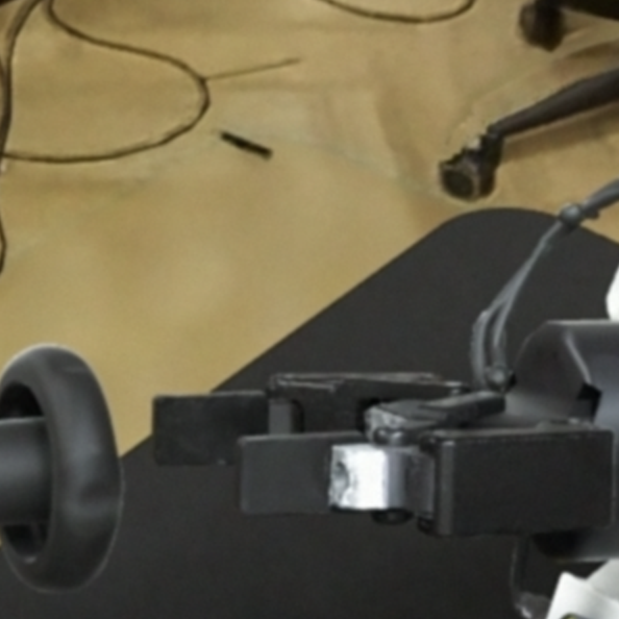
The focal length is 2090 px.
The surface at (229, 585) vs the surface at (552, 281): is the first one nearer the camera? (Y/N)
Y.
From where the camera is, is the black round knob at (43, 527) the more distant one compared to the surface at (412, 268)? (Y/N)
N.
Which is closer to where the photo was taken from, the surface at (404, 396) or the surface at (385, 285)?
surface at (404, 396)
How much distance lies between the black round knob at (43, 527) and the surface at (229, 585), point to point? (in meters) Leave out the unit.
0.250
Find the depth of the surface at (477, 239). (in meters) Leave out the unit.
1.081
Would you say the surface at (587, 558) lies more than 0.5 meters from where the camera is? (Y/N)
Y.
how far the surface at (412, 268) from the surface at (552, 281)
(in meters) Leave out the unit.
0.071
